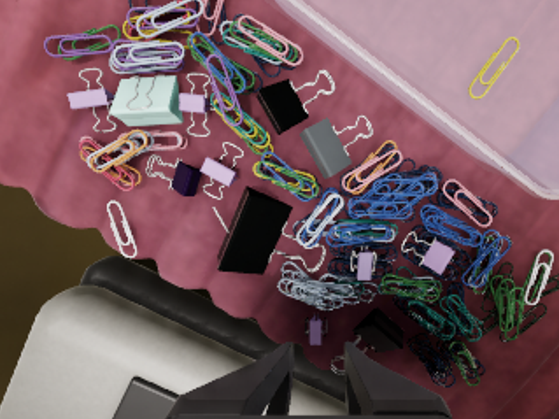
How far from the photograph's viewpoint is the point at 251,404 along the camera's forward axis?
8.3 centimetres

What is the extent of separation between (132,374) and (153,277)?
0.143 m

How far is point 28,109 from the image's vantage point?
0.563 ft

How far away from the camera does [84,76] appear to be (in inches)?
6.55

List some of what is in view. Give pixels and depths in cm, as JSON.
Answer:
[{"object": "grey binder clip", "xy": [335, 162], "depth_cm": 14.6}, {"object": "small dark binder clip", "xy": [181, 179], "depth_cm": 15.9}, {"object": "mint binder clip", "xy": [137, 104], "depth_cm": 15.0}, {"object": "large black binder clip", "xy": [251, 220], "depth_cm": 15.0}]

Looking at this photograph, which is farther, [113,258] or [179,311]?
[113,258]

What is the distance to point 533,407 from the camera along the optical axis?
0.159 m

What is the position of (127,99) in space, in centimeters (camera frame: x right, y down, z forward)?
(-6.3, -4.7, 15.3)

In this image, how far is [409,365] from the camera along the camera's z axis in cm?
16.7

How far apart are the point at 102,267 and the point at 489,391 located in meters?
0.483

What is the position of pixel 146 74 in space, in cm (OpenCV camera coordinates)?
(-5.8, -6.0, 16.0)

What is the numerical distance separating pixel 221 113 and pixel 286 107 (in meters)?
0.028

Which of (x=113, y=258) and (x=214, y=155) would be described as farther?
(x=113, y=258)

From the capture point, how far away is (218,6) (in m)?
0.146

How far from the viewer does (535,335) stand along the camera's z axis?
15.2cm

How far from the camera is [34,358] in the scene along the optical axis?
0.409m

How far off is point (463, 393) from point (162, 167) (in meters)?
0.203

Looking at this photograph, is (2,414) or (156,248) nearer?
(156,248)
